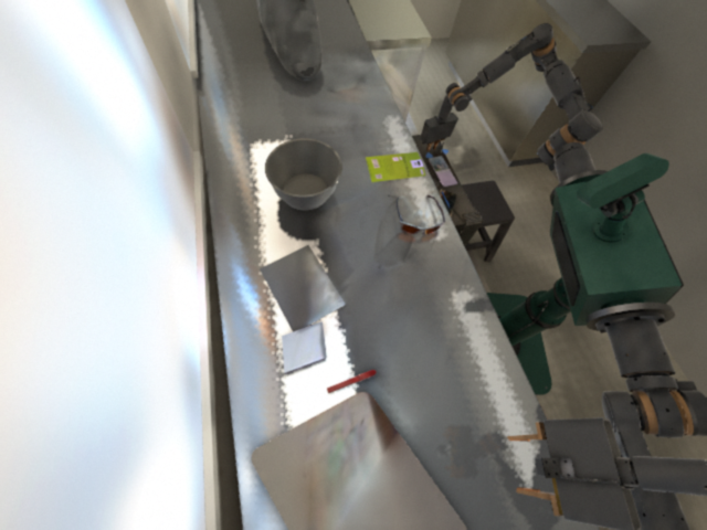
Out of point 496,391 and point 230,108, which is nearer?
point 496,391

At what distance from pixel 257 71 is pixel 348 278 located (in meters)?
0.993

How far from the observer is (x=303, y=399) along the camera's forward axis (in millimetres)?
814

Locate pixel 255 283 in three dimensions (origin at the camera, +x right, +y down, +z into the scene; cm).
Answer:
(-27.7, 5.2, 94.3)

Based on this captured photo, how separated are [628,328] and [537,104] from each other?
1.863 m

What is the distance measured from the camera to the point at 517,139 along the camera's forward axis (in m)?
2.323

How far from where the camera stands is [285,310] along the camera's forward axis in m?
0.908

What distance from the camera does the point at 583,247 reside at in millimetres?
812

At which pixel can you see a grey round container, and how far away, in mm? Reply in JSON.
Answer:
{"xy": [301, 163], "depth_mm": 1096}

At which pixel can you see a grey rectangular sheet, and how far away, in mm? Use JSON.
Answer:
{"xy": [296, 284], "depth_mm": 945}

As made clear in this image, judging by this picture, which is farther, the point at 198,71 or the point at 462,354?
the point at 198,71

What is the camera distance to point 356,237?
1028mm

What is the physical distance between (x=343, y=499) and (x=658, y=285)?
32.15 inches

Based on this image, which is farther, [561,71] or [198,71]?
[198,71]

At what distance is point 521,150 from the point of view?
2.365m

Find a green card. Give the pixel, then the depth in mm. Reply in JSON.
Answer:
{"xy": [407, 167], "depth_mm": 1164}

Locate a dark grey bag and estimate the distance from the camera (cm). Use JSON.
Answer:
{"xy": [297, 25], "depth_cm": 128.3}

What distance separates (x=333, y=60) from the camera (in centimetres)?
141.8

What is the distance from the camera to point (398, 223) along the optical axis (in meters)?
1.060

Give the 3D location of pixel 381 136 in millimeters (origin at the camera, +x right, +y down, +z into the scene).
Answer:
(104, -475, 1230)

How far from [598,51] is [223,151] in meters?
1.970
